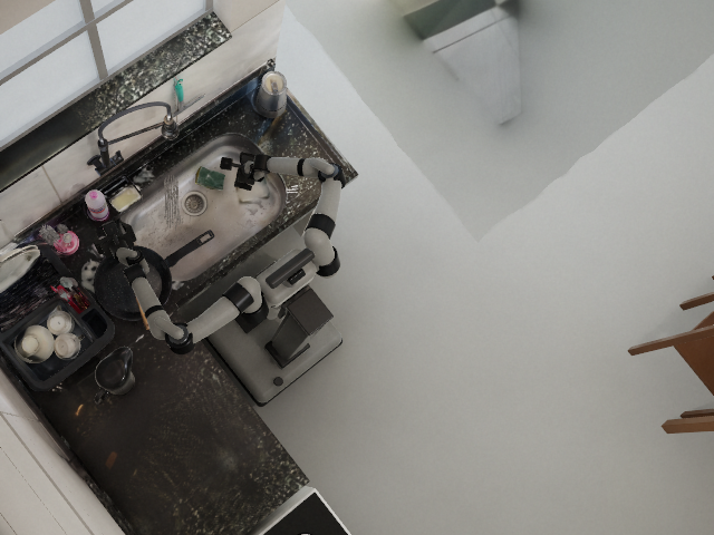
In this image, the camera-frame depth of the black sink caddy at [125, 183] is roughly 3.62m.
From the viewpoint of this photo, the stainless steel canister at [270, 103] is 3.62m away.
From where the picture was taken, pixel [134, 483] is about 3.43m away.
